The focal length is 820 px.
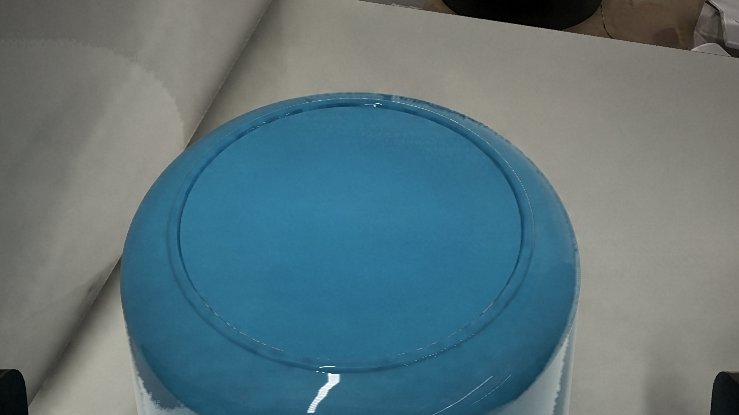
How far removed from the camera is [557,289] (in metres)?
0.10

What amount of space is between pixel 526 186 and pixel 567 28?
0.87m

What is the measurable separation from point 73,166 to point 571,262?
121 mm

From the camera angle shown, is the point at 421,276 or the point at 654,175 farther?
the point at 654,175

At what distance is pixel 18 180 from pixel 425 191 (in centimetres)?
9.5

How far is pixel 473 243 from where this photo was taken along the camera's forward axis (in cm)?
9.7

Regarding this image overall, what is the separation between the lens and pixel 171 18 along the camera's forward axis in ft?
0.70

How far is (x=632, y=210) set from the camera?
0.22 metres

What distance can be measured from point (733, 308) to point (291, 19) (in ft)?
0.54

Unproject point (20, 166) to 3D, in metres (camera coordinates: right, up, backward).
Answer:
(-0.067, 0.008, -0.161)

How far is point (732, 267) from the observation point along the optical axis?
0.20 m

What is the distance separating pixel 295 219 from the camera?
100mm

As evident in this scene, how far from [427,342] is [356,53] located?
0.618ft

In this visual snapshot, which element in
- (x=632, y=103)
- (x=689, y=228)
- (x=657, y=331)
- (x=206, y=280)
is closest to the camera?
(x=206, y=280)

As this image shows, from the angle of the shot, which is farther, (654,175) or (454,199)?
(654,175)

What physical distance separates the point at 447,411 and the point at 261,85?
0.18m

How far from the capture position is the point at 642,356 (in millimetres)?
186

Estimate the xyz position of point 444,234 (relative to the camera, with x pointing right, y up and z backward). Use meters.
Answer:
(0.009, -0.003, -0.098)

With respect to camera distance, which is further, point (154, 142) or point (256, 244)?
point (154, 142)

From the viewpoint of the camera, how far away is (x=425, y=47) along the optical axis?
267mm

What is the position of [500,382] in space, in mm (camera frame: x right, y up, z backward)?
(14, -19, -87)

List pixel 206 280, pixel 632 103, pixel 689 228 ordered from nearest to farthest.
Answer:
1. pixel 206 280
2. pixel 689 228
3. pixel 632 103

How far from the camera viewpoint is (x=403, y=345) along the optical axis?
0.287ft
